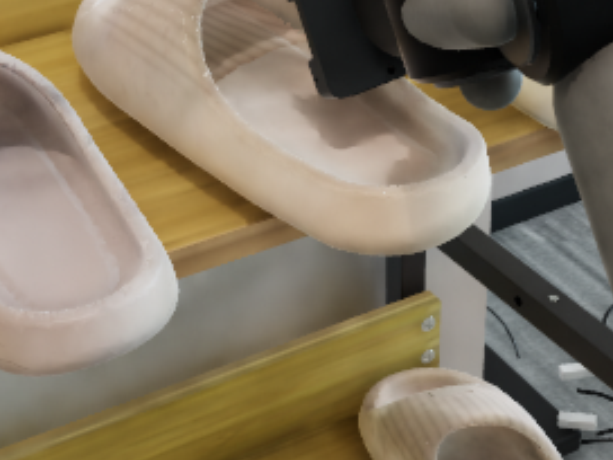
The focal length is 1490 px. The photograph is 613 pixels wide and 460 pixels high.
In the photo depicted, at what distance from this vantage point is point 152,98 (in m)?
0.695

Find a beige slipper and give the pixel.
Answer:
(343, 177)

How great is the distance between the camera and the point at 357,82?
64.0 cm

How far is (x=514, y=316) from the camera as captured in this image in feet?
6.555

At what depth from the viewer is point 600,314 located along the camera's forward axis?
199.8 centimetres

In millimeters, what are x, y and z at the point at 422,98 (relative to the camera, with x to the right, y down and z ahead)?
(53, -60, 674)

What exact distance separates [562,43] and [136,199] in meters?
0.270

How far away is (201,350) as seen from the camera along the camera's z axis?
3.576 feet

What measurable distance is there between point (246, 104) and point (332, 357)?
414mm

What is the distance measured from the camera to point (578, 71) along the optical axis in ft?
1.589

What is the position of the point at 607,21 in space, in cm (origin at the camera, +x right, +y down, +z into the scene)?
(9.6, -6.6, 47.3)

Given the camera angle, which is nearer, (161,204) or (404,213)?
(404,213)

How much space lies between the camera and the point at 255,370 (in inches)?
41.19

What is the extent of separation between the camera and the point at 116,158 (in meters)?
0.718

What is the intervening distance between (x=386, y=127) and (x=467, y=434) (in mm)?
450

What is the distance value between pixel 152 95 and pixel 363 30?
115 millimetres
